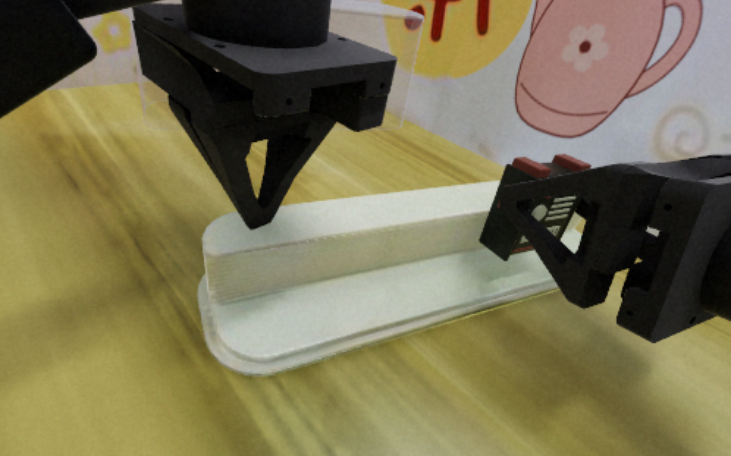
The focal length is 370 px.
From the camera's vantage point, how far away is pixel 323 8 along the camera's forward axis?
13.6 cm

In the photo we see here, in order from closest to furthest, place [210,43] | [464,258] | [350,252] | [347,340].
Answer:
1. [210,43]
2. [347,340]
3. [350,252]
4. [464,258]

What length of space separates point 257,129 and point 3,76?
7.7 centimetres

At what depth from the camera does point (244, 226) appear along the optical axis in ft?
0.68

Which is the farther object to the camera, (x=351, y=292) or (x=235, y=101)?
(x=351, y=292)

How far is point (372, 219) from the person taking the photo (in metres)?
0.23

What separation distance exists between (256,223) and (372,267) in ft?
0.28

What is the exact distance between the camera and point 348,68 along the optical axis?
127 millimetres

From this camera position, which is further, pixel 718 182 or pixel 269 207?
pixel 269 207

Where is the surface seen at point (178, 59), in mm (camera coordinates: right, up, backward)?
(-74, 67, -142)

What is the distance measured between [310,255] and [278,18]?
125 millimetres

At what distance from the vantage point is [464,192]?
0.29 metres

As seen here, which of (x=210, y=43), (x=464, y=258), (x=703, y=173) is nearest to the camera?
(x=210, y=43)

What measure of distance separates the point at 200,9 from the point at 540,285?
266 mm

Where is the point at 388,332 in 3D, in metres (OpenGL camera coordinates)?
(0.013, -0.062, -0.217)

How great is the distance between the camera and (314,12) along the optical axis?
133mm

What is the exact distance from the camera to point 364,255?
0.24 meters

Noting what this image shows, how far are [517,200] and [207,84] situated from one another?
0.574 ft

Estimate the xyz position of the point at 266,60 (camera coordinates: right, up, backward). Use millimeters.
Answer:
(-32, 53, -116)

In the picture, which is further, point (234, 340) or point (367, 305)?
point (367, 305)

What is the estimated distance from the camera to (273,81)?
0.355 feet

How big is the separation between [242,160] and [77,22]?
7.2 cm

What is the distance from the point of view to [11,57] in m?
0.08
